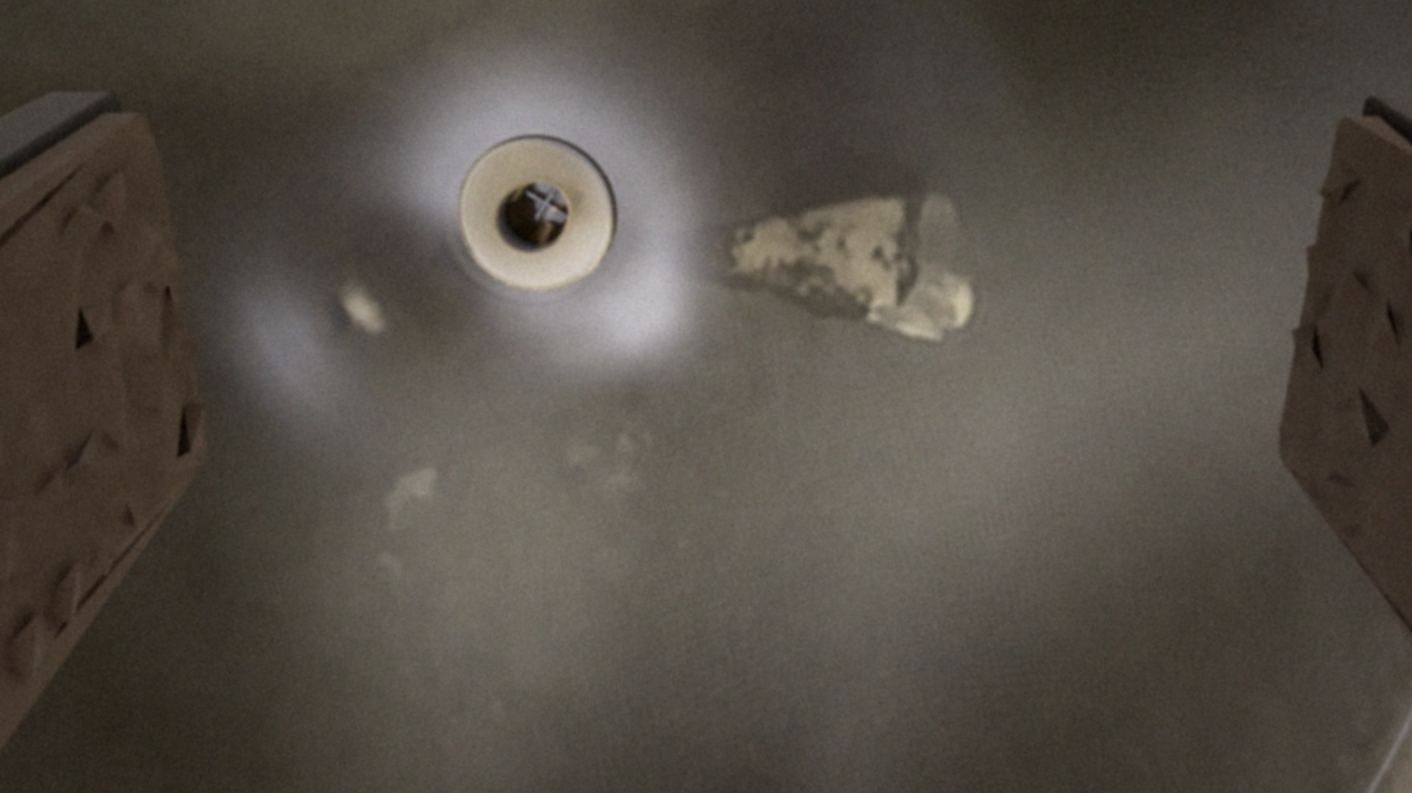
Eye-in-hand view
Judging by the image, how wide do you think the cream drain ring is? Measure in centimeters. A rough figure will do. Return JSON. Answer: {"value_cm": 6}
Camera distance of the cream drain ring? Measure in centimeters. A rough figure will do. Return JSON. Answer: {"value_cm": 48}
